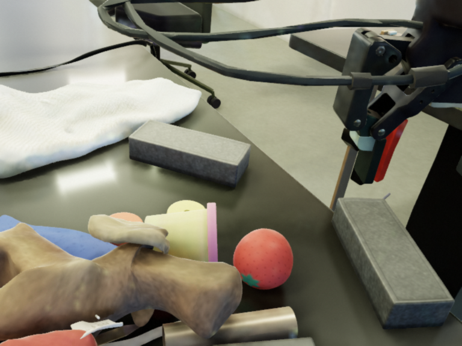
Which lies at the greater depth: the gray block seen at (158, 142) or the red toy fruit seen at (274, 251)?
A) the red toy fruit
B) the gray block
B
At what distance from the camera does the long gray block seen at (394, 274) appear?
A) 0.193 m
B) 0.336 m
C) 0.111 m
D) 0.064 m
B
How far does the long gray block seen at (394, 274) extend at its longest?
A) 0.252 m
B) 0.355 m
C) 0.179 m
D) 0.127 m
D
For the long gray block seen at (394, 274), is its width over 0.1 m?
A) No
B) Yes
A
